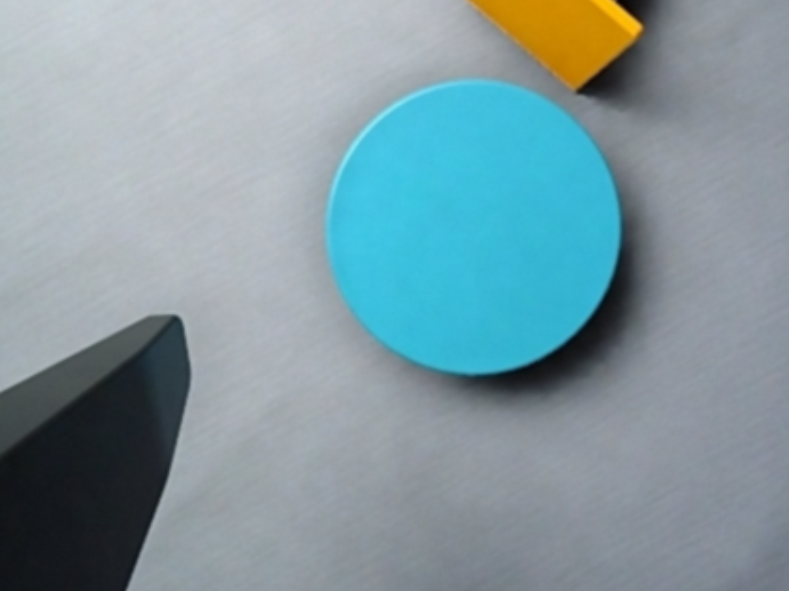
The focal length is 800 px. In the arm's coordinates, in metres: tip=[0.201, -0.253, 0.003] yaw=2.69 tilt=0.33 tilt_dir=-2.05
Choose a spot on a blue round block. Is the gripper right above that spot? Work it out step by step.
Blue round block: pixel (473, 191)
Where the gripper would land: (485, 305)
Error right in the image ≈ -0.002 m
Error up in the image ≈ 0.020 m
Image right, in the arm's axes = (cos(yaw), sin(yaw)) = (cos(2.69), sin(2.69)) = (-0.900, 0.436)
Image up, in the arm's axes = (-sin(yaw), cos(yaw)) = (-0.436, -0.900)
Move = error right × image right + error up × image up = -0.002 × (-0.900, 0.436) + 0.020 × (-0.436, -0.900) = (-0.007, -0.019) m
Target = tip + move = (0.201, -0.253) + (-0.007, -0.019) = (0.194, -0.272) m
Distance to move = √((-0.007)² + (-0.019)²) = 0.02025 m
Lined up (within 0.02 m)? 0.02025 ≥ 0.02, so no
